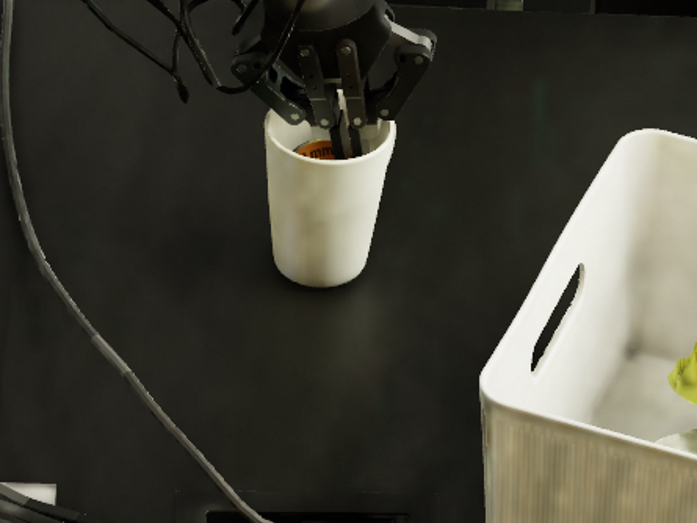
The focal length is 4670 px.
- How far is the spot at pixel x=652, y=437 from me, looking through this camera? (Unit: cm)
= 289
- Along the viewing direction, how far away is the spot at pixel x=321, y=462? (Unit: cm)
= 286
- What's the depth to the spot at pixel x=622, y=373? (Unit: cm)
= 293
- From this vantage point, how far off is the spot at pixel x=350, y=468? (Unit: cm)
= 285
- depth from camera for the spot at pixel x=199, y=218
(Unit: cm)
= 305
- I need the actual distance from the spot at pixel x=157, y=215 to the spot at pixel x=5, y=281, not the on-screen one. (Unit: cm)
= 12
- Distance from the spot at pixel x=622, y=373 to the spot at pixel x=321, y=462? (Unit: cm)
= 21
